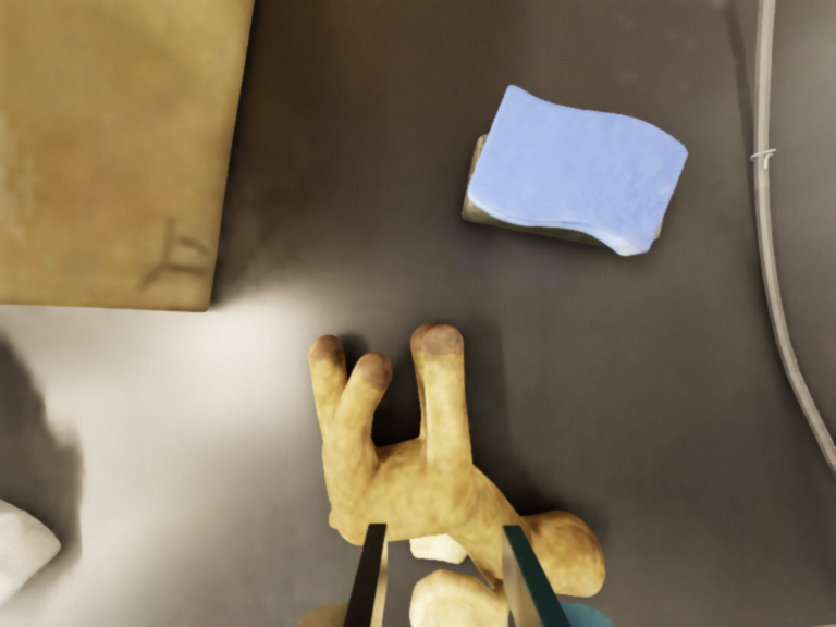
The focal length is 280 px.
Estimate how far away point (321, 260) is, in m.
0.208
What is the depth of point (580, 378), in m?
0.204
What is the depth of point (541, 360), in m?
0.205
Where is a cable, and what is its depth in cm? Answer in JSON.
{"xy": [765, 63], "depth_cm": 17.1}
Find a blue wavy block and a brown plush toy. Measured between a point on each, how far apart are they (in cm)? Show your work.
Blue wavy block: pixel (556, 183), depth ≈ 15.7 cm
Brown plush toy: pixel (384, 486), depth ≈ 15.4 cm
Gap in the image plane ≈ 19.6 cm
Depth gap = 15.7 − 15.4 = 0.3 cm
Straight-line distance = √(gap in the image plane² + depth gap²) = √(19.6² + 0.3²) = 19.6 cm
